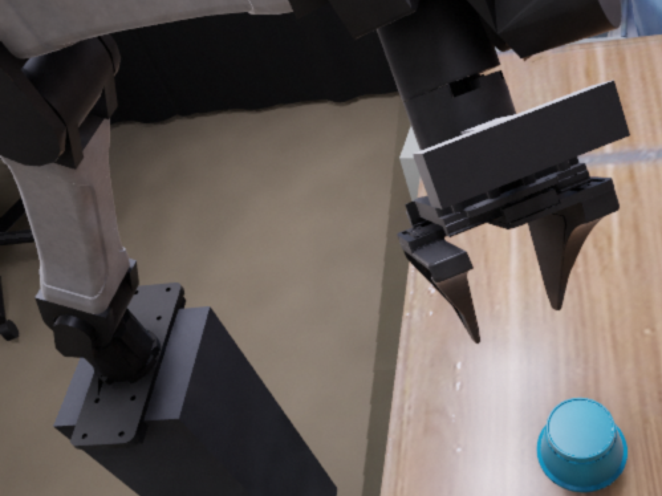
Input: Quick one: is the blue cup under 3 cm wide? True or false?
Output: False
